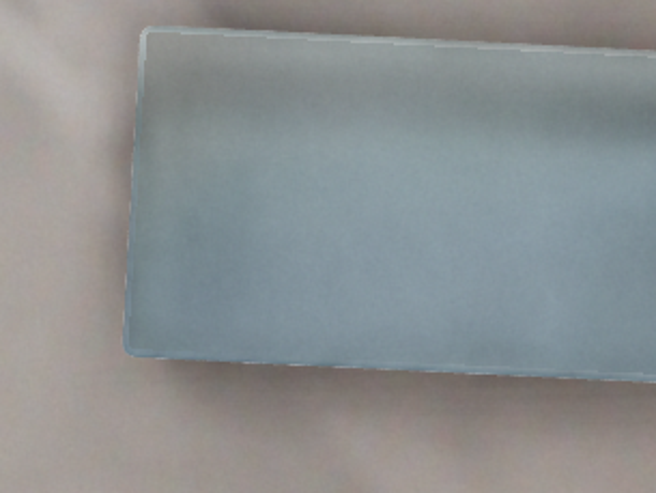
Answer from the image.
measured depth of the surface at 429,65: 13.1cm.
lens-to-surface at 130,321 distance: 13.2cm.
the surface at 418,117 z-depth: 13.1cm.
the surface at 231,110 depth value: 13.2cm.
